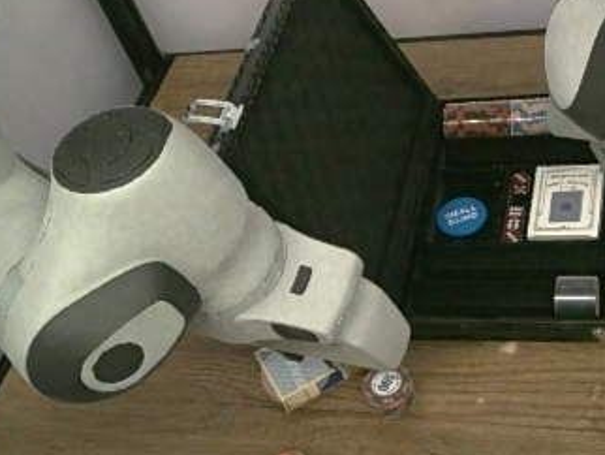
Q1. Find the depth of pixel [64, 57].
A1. I'd say 46.5 in.

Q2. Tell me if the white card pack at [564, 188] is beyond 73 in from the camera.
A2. no

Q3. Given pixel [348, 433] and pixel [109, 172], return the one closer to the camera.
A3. Pixel [109, 172] is nearer.

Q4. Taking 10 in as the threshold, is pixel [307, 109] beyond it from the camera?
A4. yes

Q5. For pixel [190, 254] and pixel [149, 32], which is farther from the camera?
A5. Pixel [149, 32] sits farther back.

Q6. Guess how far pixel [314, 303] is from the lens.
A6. Close to 24.6 in.

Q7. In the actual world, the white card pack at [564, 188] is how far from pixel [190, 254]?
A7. Roughly 16.8 in.

